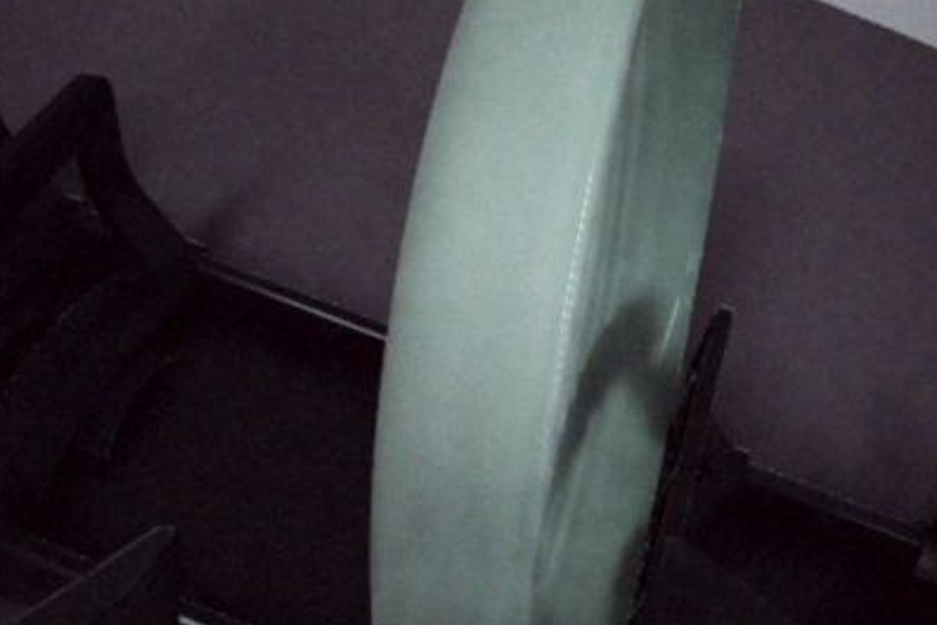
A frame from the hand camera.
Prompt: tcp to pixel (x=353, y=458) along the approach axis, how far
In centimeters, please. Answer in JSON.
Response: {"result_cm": 14.4}

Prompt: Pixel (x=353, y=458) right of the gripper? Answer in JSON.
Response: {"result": false}

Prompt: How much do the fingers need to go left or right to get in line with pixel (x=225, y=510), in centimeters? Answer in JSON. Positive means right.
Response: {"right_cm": -5.4}

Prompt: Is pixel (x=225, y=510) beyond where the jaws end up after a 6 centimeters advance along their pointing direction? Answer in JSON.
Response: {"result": true}

